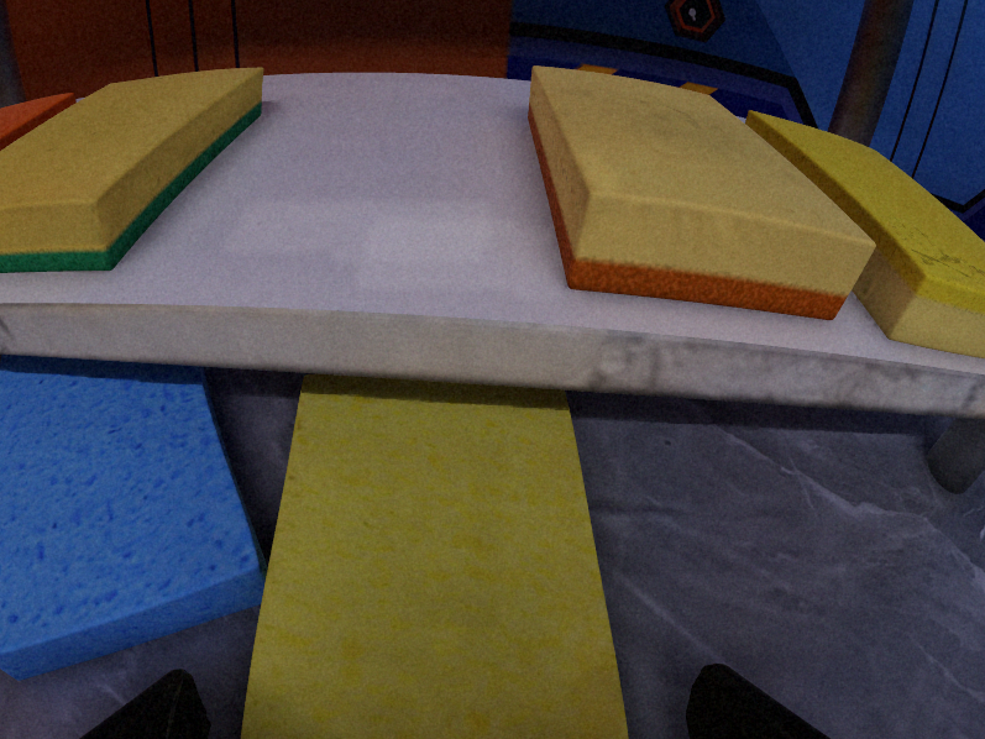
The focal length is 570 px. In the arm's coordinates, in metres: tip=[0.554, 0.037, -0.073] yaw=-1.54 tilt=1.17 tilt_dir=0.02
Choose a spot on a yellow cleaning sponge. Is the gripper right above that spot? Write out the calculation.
Yellow cleaning sponge: pixel (413, 592)
Going straight down, the gripper lands at: (445, 720)
Offset right in the picture ≈ -0.006 m
Offset up in the picture ≈ 0.027 m
Picture right, in the arm's axes = (cos(yaw), sin(yaw)) = (cos(-1.54), sin(-1.54)) = (0.031, -1.000)
Picture up, in the arm's axes = (-sin(yaw), cos(yaw)) = (1.000, 0.031)
Move = offset right × picture right + offset up × picture up = -0.006 × (0.031, -1.000) + 0.027 × (1.000, 0.031) = (0.027, 0.007) m
Target = tip + move = (0.554, 0.037) + (0.027, 0.007) = (0.581, 0.044) m
Distance to move = √(0.027² + 0.007²) = 0.028 m
Lined up (within 0.02 m)? 0.028 ≥ 0.02, so no
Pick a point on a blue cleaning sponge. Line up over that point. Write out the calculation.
Blue cleaning sponge: pixel (79, 468)
Going straight down, the gripper lands at: (445, 720)
Offset right in the picture ≈ -0.098 m
Offset up in the picture ≈ 0.055 m
Picture right, in the arm's axes = (cos(yaw), sin(yaw)) = (cos(-1.54), sin(-1.54)) = (0.031, -1.000)
Picture up, in the arm's axes = (-sin(yaw), cos(yaw)) = (1.000, 0.031)
Move = offset right × picture right + offset up × picture up = -0.098 × (0.031, -1.000) + 0.055 × (1.000, 0.031) = (0.052, 0.100) m
Target = tip + move = (0.554, 0.037) + (0.052, 0.100) = (0.606, 0.137) m
Distance to move = √(0.052² + 0.100²) = 0.113 m
Lined up already (within 0.02 m)? 0.113 ≥ 0.02, so no
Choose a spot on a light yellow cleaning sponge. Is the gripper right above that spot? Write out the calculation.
Light yellow cleaning sponge: pixel (674, 164)
Going straight down, the gripper lands at: (445, 720)
Offset right in the picture ≈ 0.048 m
Offset up in the picture ≈ 0.089 m
Picture right, in the arm's axes = (cos(yaw), sin(yaw)) = (cos(-1.54), sin(-1.54)) = (0.031, -1.000)
Picture up, in the arm's axes = (-sin(yaw), cos(yaw)) = (1.000, 0.031)
Move = offset right × picture right + offset up × picture up = 0.048 × (0.031, -1.000) + 0.089 × (1.000, 0.031) = (0.090, -0.045) m
Target = tip + move = (0.554, 0.037) + (0.090, -0.045) = (0.644, -0.008) m
Distance to move = √(0.090² + (-0.045)²) = 0.101 m
Lined up (within 0.02 m)? 0.101 ≥ 0.02, so no
